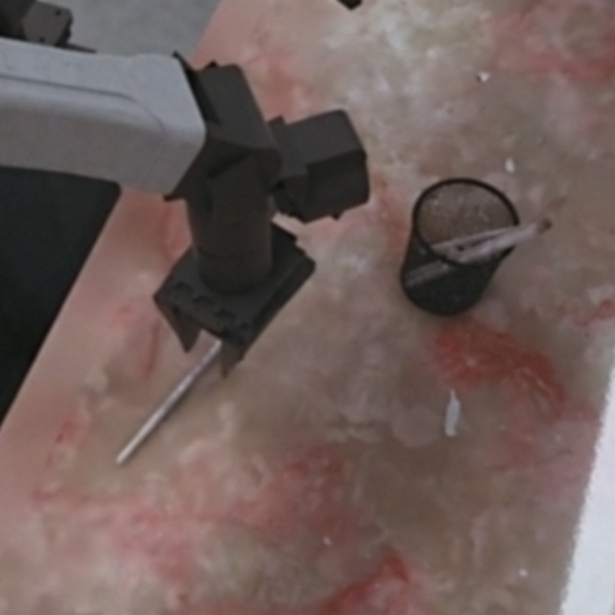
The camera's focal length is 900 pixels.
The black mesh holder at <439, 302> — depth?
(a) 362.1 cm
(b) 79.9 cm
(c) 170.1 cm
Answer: (b) 79.9 cm
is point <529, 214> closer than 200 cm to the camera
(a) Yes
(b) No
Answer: (a) Yes
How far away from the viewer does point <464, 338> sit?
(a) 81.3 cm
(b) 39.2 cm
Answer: (a) 81.3 cm
